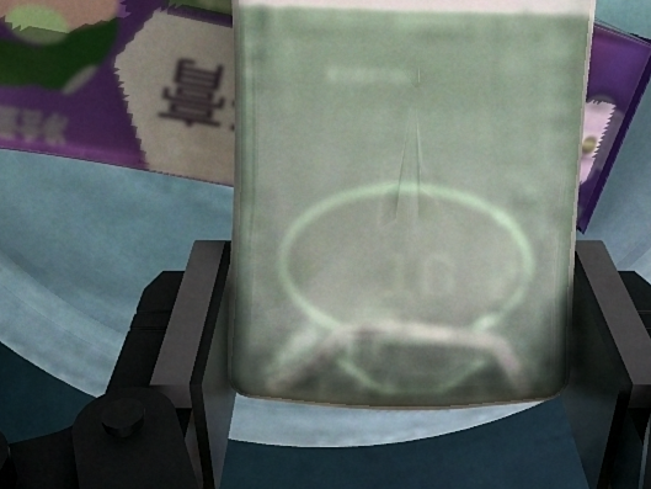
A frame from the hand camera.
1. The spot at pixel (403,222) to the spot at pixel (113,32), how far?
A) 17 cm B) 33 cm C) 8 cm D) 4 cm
C
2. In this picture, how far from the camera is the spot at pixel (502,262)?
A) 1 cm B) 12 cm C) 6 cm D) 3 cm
B
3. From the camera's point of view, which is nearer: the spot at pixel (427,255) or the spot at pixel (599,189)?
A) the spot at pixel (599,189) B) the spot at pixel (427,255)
B
